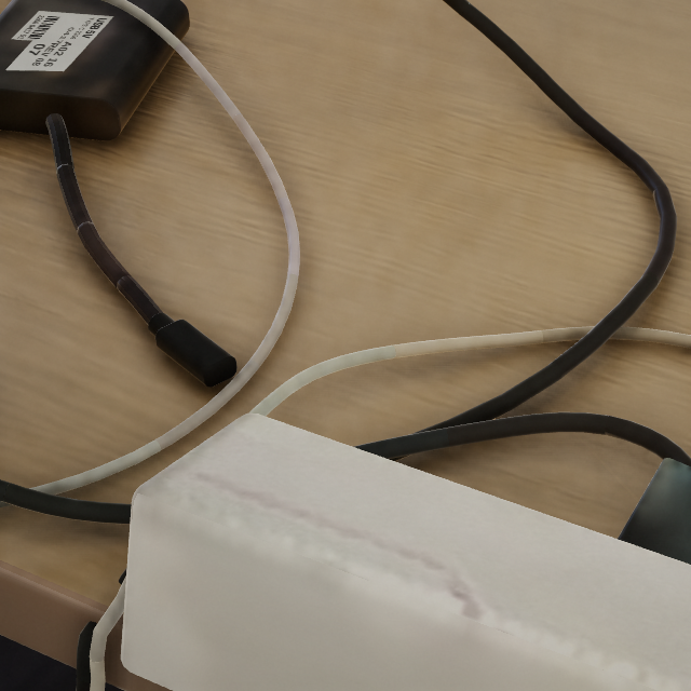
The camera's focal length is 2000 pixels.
[request] Answer this for the image: the spot at pixel (274,528) closer to the camera than the black cable seen at (658,272)? Answer yes or no.
[reply] yes
[request] what is distance between the black cable seen at (658,272) and the spot at pixel (333,243)
(Unit: centimeters) Leave out the unit.
[reply] 11.0
[request] Could you estimate how far the spot at pixel (369,282) is from the camera? (Unit: centimeters) Leave out the unit.
[reply] 64.9
[request] Report the depth value at the spot at pixel (333,243). (Unit: centimeters) Leave out the unit.
[reply] 66.8
[request] Is the spot at pixel (114,203) further back in the scene than the spot at pixel (363,500)? Answer yes or no.
[reply] yes
